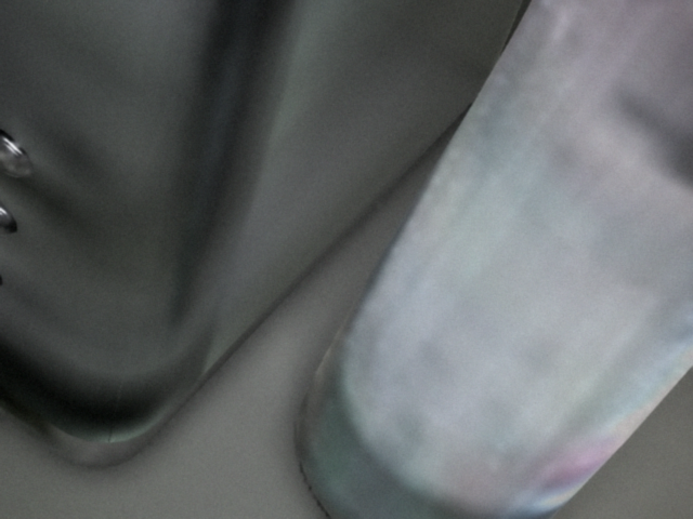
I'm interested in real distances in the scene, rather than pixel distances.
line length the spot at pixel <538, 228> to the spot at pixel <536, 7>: 4 centimeters
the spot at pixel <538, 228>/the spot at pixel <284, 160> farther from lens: the spot at pixel <284, 160>
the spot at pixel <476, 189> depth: 26 centimeters
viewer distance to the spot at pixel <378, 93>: 33 centimeters
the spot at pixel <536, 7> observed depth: 24 centimeters
